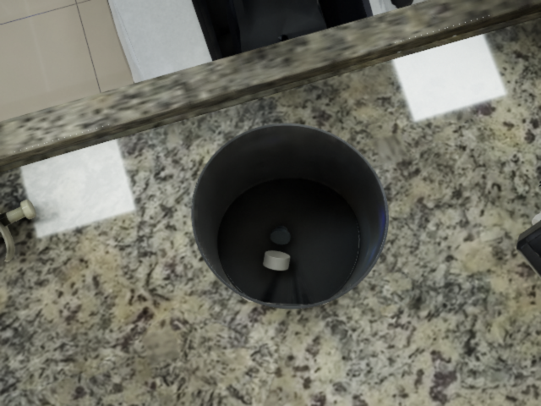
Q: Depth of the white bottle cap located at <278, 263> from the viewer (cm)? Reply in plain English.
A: I'd say 58.4 cm.
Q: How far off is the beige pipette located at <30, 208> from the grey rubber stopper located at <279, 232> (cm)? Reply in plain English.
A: It's about 22.8 cm.
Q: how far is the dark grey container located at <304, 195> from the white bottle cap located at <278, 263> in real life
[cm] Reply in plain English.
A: Straight line: 7.5 cm.
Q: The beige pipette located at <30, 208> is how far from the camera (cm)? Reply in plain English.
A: That's 59.7 cm.
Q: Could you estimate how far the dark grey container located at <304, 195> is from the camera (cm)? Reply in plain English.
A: I'd say 62.0 cm.
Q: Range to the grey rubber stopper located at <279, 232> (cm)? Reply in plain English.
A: 59.7 cm or so.
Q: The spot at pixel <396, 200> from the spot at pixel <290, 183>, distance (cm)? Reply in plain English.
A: Approximately 10.2 cm.
